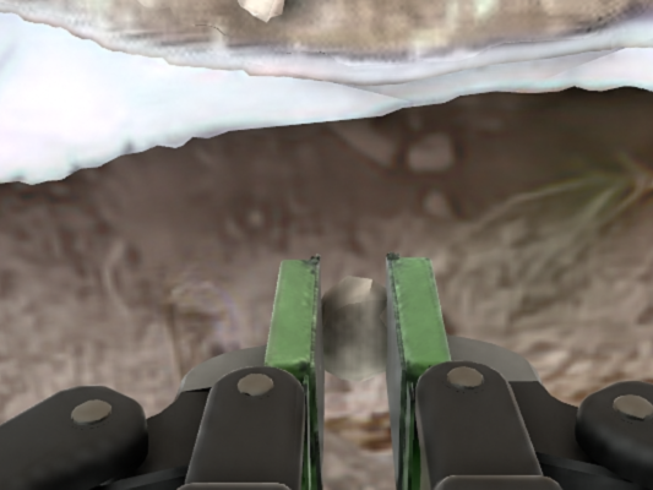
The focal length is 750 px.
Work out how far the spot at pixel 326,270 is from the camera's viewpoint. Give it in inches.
11.3 in

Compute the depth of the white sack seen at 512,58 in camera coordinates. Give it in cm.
24.4 cm

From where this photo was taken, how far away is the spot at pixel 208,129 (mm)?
238 mm

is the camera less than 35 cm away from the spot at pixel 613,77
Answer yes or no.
Yes

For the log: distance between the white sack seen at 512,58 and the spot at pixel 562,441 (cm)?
18.1 cm

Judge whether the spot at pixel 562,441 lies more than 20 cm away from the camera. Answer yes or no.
No

